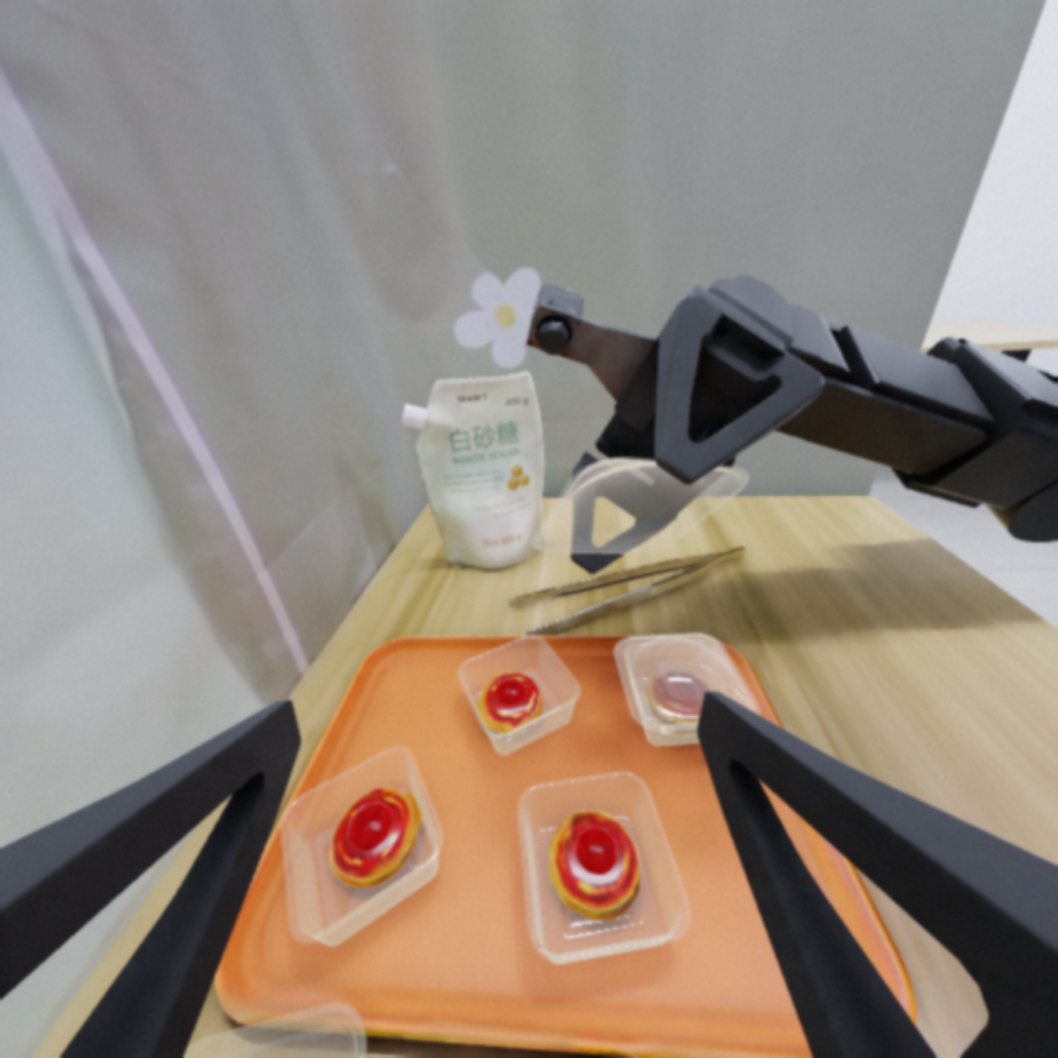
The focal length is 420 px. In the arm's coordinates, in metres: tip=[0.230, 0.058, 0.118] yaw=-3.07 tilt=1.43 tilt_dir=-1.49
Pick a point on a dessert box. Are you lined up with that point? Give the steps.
Dessert box: at (561, 926)
Going straight down, the gripper lands at: (533, 935)
Error right in the picture: about 0.012 m
Error up in the picture: about 0.010 m
Picture right, in the arm's axes = (cos(yaw), sin(yaw)) = (cos(-3.07), sin(-3.07)) = (-0.997, -0.072)
Picture up, in the arm's axes = (-sin(yaw), cos(yaw)) = (0.072, -0.997)
Move = error right * picture right + error up * picture up = 0.012 * (-0.997, -0.072) + 0.010 * (0.072, -0.997) = (-0.011, -0.011) m
New position = tip + move = (0.230, 0.058) + (-0.011, -0.011) = (0.219, 0.047) m
Distance to move = sqrt((-0.011)^2 + (-0.011)^2) = 0.016 m
Lined up (within 0.02 m)? 0.016 < 0.02, so yes
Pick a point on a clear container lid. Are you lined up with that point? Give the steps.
Clear container lid: at (610, 490)
Going straight down, the gripper lands at: (533, 935)
Error right in the picture: about 0.050 m
Error up in the picture: about 0.110 m
Picture right, in the arm's axes = (cos(yaw), sin(yaw)) = (cos(-3.07), sin(-3.07)) = (-0.997, -0.072)
Picture up, in the arm's axes = (-sin(yaw), cos(yaw)) = (0.072, -0.997)
Move = error right * picture right + error up * picture up = 0.050 * (-0.997, -0.072) + 0.110 * (0.072, -0.997) = (-0.042, -0.113) m
New position = tip + move = (0.230, 0.058) + (-0.042, -0.113) = (0.188, -0.055) m
Distance to move = sqrt((-0.042)^2 + (-0.113)^2) = 0.121 m
Lined up (within 0.02 m)? 0.121 >= 0.02, so no
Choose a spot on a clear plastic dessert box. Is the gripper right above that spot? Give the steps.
Clear plastic dessert box: at (343, 908)
Going straight down, the gripper lands at: (533, 935)
Error right in the picture: about -0.092 m
Error up in the picture: about 0.025 m
Picture right, in the arm's axes = (cos(yaw), sin(yaw)) = (cos(-3.07), sin(-3.07)) = (-0.997, -0.072)
Picture up, in the arm's axes = (-sin(yaw), cos(yaw)) = (0.072, -0.997)
Move = error right * picture right + error up * picture up = -0.092 * (-0.997, -0.072) + 0.025 * (0.072, -0.997) = (0.094, -0.018) m
New position = tip + move = (0.230, 0.058) + (0.094, -0.018) = (0.324, 0.040) m
Distance to move = sqrt(0.094^2 + (-0.018)^2) = 0.096 m
Lined up (within 0.02 m)? 0.096 >= 0.02, so no
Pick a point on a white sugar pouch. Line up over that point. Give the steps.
White sugar pouch: at (475, 450)
Going straight down, the gripper lands at: (533, 935)
Error right in the picture: about -0.032 m
Error up in the picture: about 0.332 m
Picture right, in the arm's axes = (cos(yaw), sin(yaw)) = (cos(-3.07), sin(-3.07)) = (-0.997, -0.072)
Picture up, in the arm's axes = (-sin(yaw), cos(yaw)) = (0.072, -0.997)
Move = error right * picture right + error up * picture up = -0.032 * (-0.997, -0.072) + 0.332 * (0.072, -0.997) = (0.056, -0.329) m
New position = tip + move = (0.230, 0.058) + (0.056, -0.329) = (0.286, -0.271) m
Distance to move = sqrt(0.056^2 + (-0.329)^2) = 0.334 m
Lined up before the move (within 0.02 m)? 0.334 >= 0.02, so no
